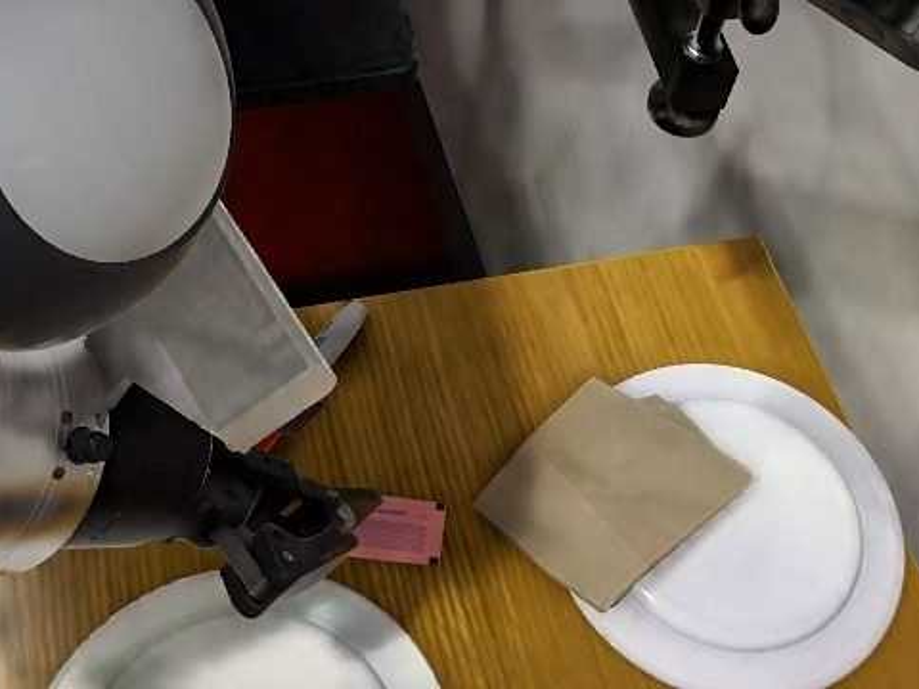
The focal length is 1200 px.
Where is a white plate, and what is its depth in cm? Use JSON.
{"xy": [828, 577], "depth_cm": 60.1}
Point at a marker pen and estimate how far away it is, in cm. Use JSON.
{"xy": [339, 326], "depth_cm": 64.1}
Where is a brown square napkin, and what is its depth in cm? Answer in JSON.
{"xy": [644, 458], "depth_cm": 62.3}
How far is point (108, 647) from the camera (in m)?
0.548
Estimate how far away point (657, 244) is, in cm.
98.0
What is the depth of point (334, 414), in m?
0.630
